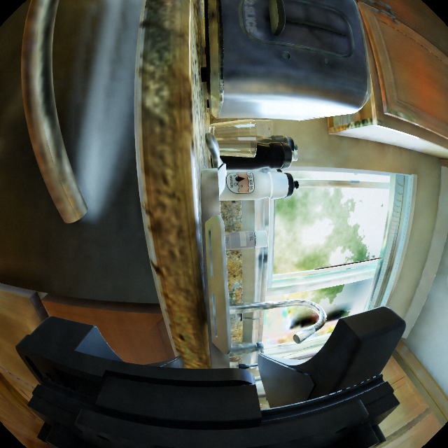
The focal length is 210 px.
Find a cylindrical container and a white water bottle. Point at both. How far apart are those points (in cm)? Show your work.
Cylindrical container: at (243, 239), depth ~ 68.0 cm
White water bottle: at (240, 188), depth ~ 50.3 cm
Difference across the image ~ 14.0 cm
Depth difference = 68.0 - 50.3 = 17.7 cm
Straight-line distance = sqrt(difference across the image**2 + depth difference**2) = sqrt(14.0**2 + 17.7**2) = 22.6 cm
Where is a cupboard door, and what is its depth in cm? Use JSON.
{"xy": [412, 87], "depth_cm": 35.4}
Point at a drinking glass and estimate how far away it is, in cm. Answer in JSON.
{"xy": [245, 140], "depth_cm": 36.9}
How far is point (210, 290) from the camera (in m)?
0.12
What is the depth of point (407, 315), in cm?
104.7
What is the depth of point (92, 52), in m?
0.11
